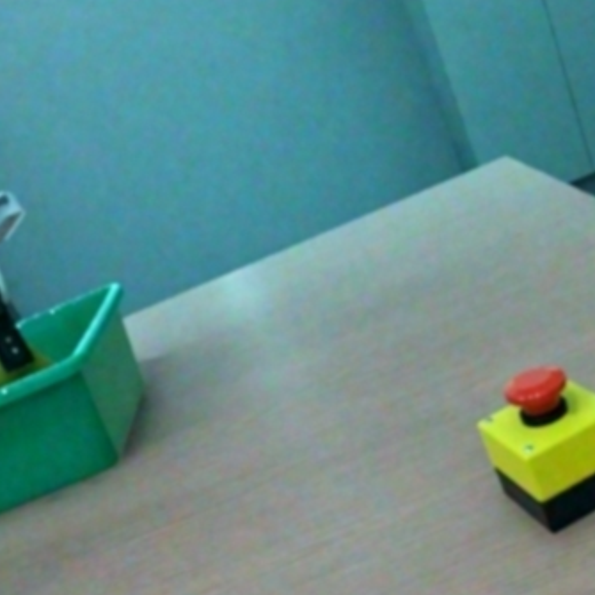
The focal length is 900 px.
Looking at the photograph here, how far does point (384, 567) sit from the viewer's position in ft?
1.874

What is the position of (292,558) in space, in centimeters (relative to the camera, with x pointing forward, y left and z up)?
(62.8, 0.4, -18.5)

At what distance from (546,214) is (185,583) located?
0.686 meters

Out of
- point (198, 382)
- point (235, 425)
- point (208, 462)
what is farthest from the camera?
point (198, 382)

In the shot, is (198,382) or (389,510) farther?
(198,382)

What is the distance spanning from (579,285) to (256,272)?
2.234ft

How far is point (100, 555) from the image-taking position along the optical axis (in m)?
0.760

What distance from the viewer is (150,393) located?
1.110 meters

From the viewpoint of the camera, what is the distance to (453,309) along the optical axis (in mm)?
948

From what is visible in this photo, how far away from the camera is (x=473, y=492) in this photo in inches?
23.95

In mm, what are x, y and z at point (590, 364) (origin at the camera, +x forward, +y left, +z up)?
(709, -236, -54)

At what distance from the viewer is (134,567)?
2.344ft

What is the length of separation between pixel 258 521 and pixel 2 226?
1.481 feet

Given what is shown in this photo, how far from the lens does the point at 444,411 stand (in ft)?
2.429

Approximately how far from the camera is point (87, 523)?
0.831 metres

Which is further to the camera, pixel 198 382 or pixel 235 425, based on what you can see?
pixel 198 382

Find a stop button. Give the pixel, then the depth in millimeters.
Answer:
[542,430], 531 millimeters

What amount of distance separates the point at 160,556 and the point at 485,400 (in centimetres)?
29.1
